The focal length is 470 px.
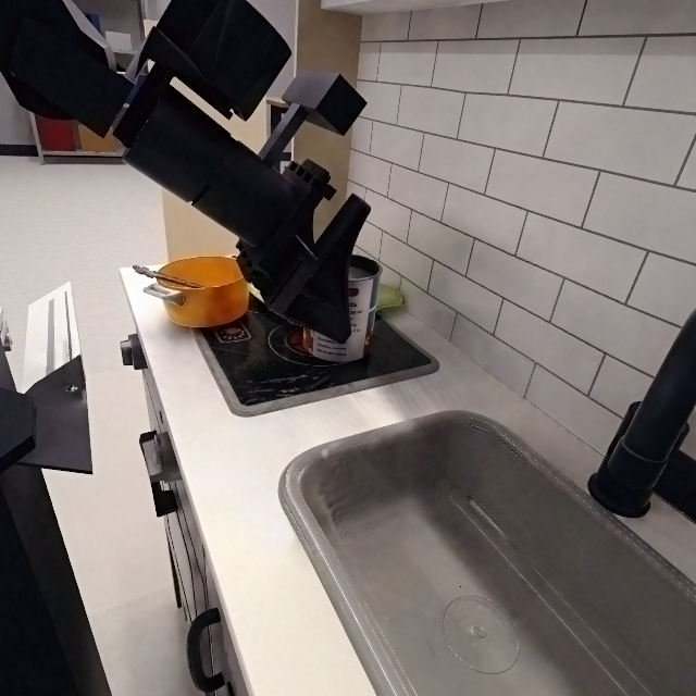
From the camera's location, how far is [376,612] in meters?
0.284

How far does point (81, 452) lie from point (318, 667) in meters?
0.199

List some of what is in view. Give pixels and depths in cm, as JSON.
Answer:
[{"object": "oven door", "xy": [162, 492], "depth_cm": 47.0}, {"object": "tap spout", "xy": [662, 407], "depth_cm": 18.4}]

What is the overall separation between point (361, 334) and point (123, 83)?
0.241m

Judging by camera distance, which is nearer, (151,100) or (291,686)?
(291,686)

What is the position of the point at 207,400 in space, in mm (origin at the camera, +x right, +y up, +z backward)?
(-107, -40, -354)

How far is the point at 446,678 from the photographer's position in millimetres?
256

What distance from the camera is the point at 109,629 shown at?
0.847 meters

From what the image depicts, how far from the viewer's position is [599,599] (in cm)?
28.0

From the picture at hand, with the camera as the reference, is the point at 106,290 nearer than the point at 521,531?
No

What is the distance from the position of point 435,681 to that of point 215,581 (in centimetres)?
13.2

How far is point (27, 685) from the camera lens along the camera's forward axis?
1.423 feet

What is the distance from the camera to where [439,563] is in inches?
12.50

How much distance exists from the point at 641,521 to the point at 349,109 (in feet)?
1.040

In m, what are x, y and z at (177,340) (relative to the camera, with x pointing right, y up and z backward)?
(-0.155, 0.006, -0.426)

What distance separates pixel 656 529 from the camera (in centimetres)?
28.6

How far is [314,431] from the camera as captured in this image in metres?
0.336

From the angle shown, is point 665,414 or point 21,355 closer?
point 665,414
